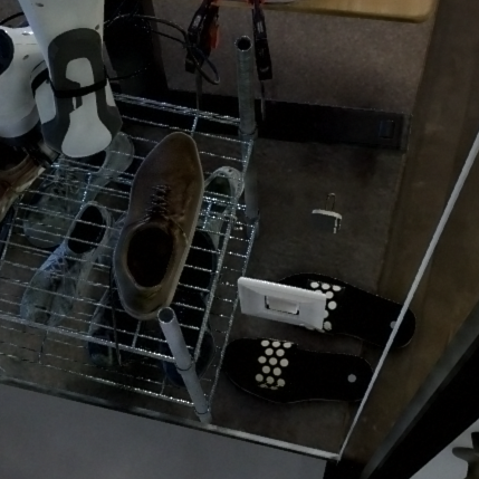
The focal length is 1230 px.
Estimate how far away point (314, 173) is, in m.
2.467
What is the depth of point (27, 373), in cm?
247.8
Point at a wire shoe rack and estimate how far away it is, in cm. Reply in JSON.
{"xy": [185, 370], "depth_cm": 183.5}
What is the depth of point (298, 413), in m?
2.379
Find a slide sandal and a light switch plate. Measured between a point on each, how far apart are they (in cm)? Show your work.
Slide sandal: pixel (347, 373), depth ≈ 236.1 cm
Light switch plate: pixel (271, 299), depth ≈ 115.8 cm
Offset across the image ≈ 34.1 cm
Depth offset = 236.1 − 115.8 = 120.3 cm
Total distance = √(offset across the image² + depth offset²) = √(34.1² + 120.3²) = 125.0 cm
